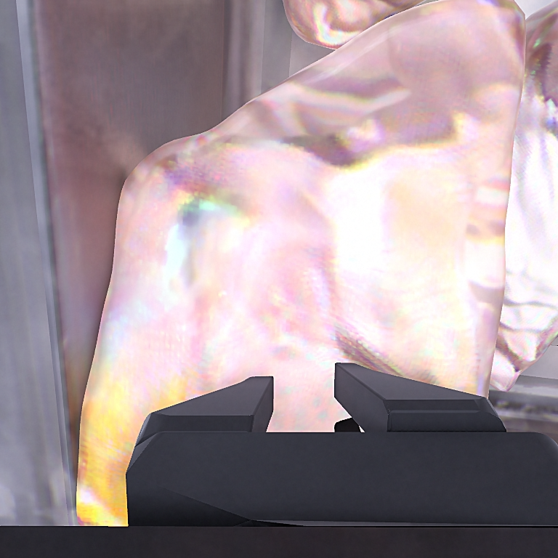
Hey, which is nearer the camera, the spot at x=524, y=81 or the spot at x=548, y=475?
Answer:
spot at x=548, y=475
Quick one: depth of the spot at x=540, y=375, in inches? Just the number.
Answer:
13.5
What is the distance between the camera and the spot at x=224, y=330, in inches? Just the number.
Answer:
5.9
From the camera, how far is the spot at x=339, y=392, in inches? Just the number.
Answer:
6.1
